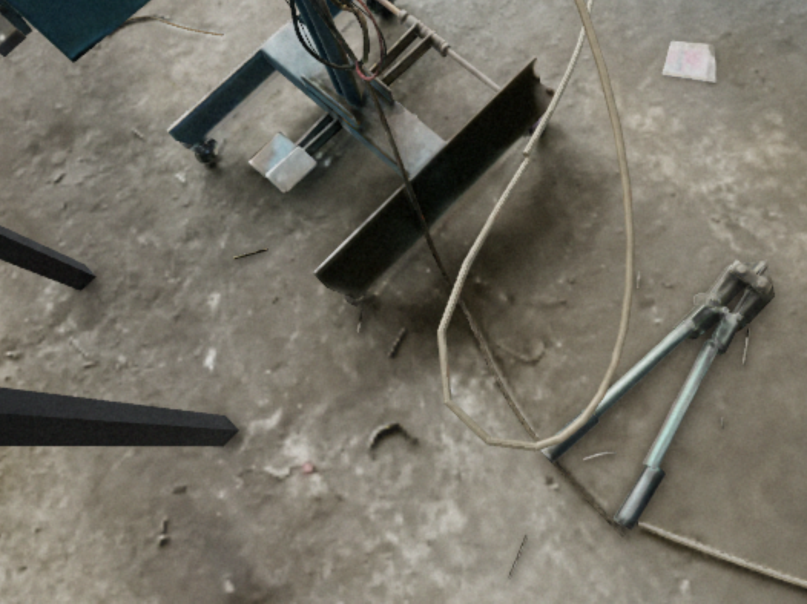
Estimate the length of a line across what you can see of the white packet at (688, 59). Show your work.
Real size ≈ 10.8 cm
Edge pixels: (666, 56), (714, 63)
Size in the image = sqrt((714 - 666)^2 + (63 - 56)^2) = 49 px
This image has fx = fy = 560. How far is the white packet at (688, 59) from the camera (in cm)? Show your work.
Distance = focal length * real size / size in the image = 560 * 10.8 / 49 = 123.4 cm
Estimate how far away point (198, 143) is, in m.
1.167
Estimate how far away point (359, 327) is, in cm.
113.4
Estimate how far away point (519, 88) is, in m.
1.091
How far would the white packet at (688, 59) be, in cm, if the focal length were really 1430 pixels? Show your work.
Distance = focal length * real size / size in the image = 1430 * 10.8 / 49 = 315.2 cm
